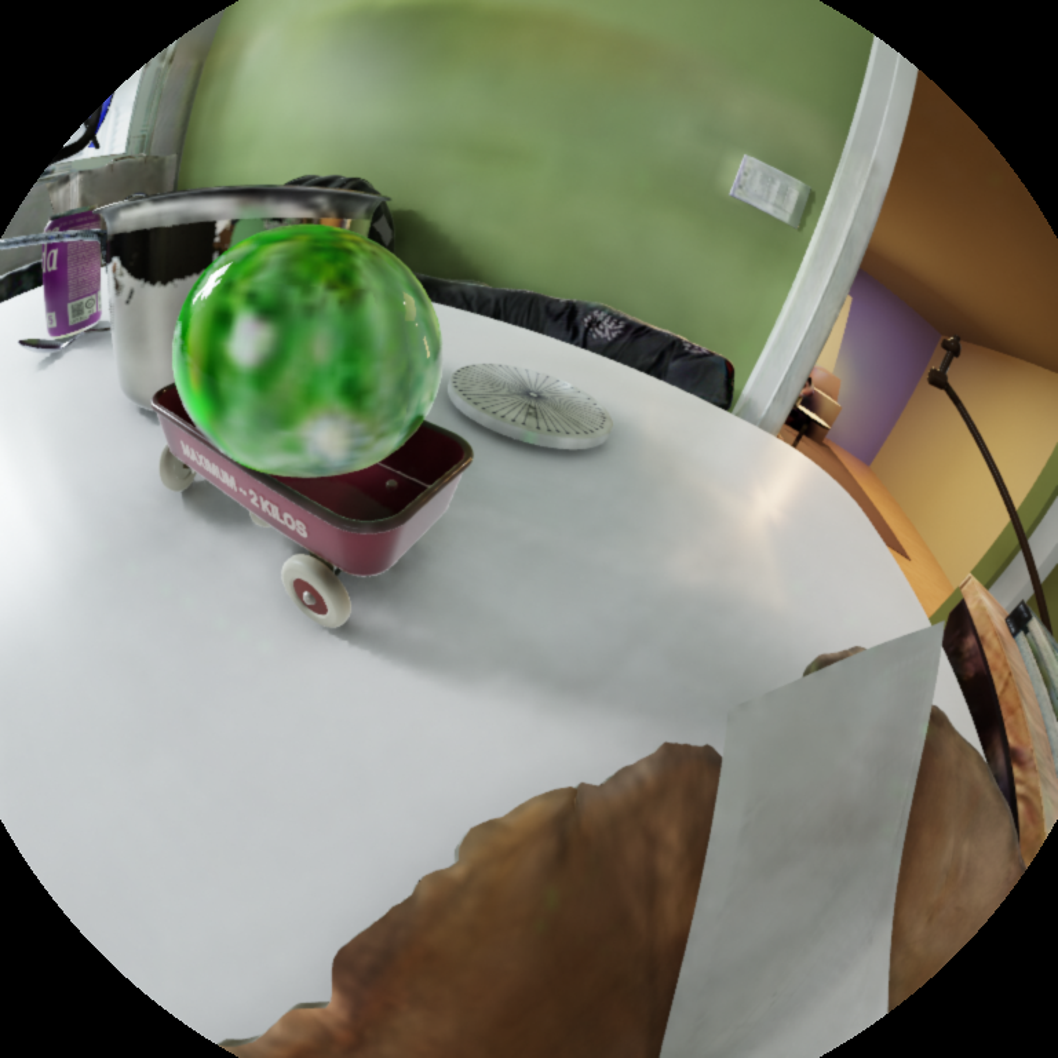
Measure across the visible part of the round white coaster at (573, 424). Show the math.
Physical size ≈ 9.8 cm
Opposite edges: (449, 379), (610, 433)
Size in pixels = √((610 − 449)² + (433 − 379)²) = 170 px
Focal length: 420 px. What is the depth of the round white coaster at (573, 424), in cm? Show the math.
Distance from the camera = focal length × physical size / size in pixels = 420 × 9.8 / 170 = 24.2 cm
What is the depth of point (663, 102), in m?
0.55
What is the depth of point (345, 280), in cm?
5.8
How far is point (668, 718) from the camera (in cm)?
10.9
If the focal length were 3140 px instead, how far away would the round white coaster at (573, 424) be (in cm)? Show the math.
Distance from the camera = focal length × physical size / size in pixels = 3140 × 9.8 / 170 = 181.0 cm
